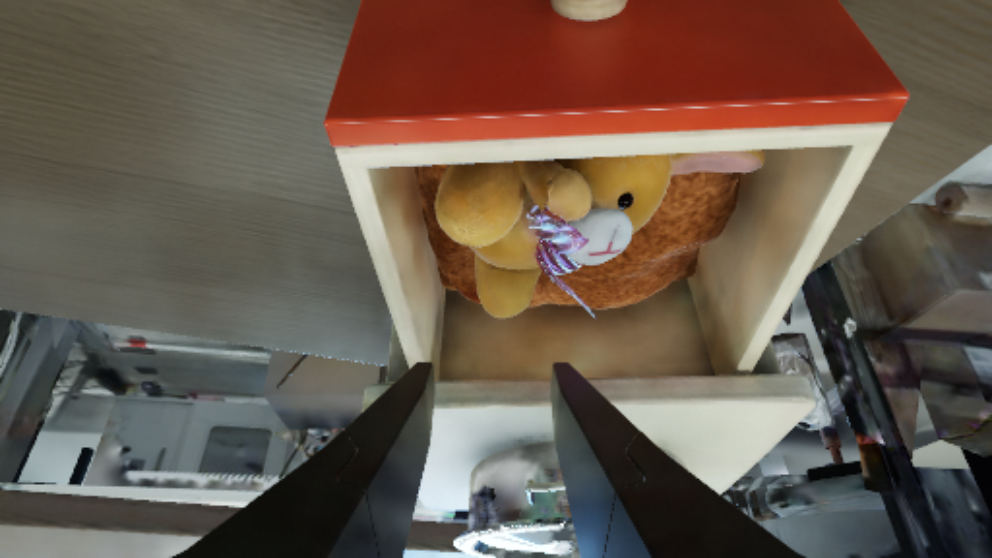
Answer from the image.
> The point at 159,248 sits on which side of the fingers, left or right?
left
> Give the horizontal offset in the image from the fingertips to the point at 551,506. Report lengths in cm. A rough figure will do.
2 right
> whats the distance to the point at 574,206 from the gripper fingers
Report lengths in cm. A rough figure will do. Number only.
5
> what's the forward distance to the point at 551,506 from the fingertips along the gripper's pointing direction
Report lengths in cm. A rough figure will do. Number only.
1
